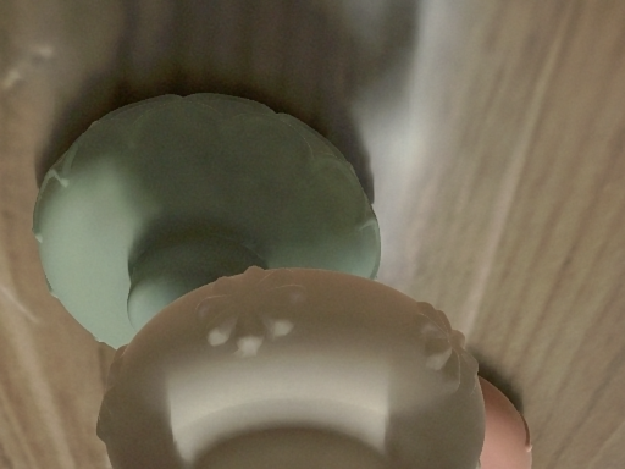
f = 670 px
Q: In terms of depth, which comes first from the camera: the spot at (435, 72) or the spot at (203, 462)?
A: The spot at (203, 462)
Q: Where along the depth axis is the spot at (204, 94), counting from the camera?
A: 5 in
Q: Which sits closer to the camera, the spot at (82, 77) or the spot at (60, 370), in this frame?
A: The spot at (82, 77)
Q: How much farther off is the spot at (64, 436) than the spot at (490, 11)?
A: 3 in
